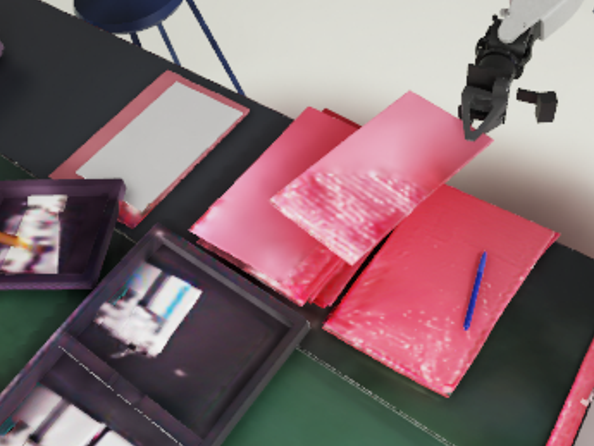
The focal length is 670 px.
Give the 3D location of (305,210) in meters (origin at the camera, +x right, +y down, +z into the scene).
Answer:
(0.013, -0.016, 0.928)

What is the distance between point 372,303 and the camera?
35.87 inches

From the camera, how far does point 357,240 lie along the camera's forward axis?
88.6cm

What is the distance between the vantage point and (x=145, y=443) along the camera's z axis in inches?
33.85

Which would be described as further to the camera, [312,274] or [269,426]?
[312,274]

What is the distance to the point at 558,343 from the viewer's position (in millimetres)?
845

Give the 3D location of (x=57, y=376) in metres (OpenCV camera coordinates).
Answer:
(-0.324, 0.210, 0.937)

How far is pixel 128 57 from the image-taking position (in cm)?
131.1

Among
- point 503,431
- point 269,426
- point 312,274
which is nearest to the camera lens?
point 503,431

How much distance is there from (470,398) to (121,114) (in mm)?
773

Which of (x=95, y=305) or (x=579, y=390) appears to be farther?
(x=95, y=305)

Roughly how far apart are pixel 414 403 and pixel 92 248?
52.5 centimetres

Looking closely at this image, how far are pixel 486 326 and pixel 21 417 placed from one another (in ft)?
2.048

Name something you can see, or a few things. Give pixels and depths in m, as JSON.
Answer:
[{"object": "red bag", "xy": [427, 321], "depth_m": 0.882}, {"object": "dark tray", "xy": [212, 348], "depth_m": 0.921}]

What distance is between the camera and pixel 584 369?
2.672ft

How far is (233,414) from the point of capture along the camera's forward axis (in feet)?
2.743

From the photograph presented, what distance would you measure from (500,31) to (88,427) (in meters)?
0.815

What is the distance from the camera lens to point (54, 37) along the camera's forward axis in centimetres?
138.1
